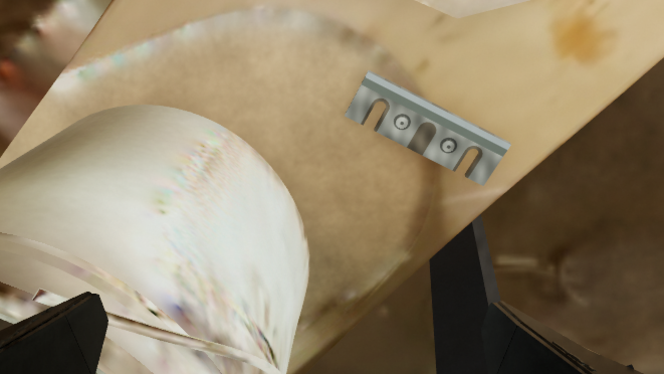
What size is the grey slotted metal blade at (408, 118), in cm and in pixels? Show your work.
True span ≈ 8.5 cm
Opposite edges: (356, 92), (497, 164)
Apparent span = √((497 - 356)² + (164 - 92)²) = 158 px
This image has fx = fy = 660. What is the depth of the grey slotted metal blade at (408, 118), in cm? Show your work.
Distance = focal length · true span / apparent span = 660 · 8.5 / 158 = 35.5 cm
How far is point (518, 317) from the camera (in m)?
0.132
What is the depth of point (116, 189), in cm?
27.3
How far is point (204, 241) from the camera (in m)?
0.273
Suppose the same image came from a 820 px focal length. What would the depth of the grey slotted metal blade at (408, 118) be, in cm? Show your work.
Distance = focal length · true span / apparent span = 820 · 8.5 / 158 = 44.1 cm
